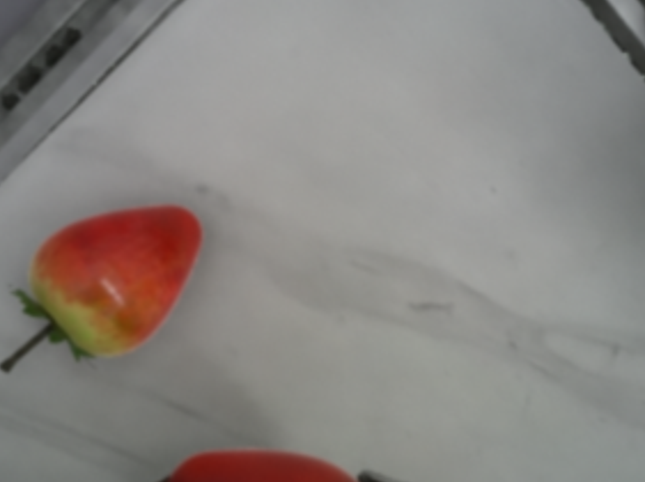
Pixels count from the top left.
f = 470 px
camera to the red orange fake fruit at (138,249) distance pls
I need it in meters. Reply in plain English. Estimated at 0.163 m.
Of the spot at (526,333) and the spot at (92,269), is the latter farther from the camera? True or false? False
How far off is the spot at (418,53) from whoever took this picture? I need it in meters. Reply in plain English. That's 0.221 m.
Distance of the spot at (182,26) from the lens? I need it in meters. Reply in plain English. The camera is 0.209 m from the spot at (182,26).
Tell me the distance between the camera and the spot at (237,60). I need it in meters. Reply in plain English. It's 0.212 m away.
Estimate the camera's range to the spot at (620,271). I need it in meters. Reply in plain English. The spot at (620,271) sits about 0.235 m away.
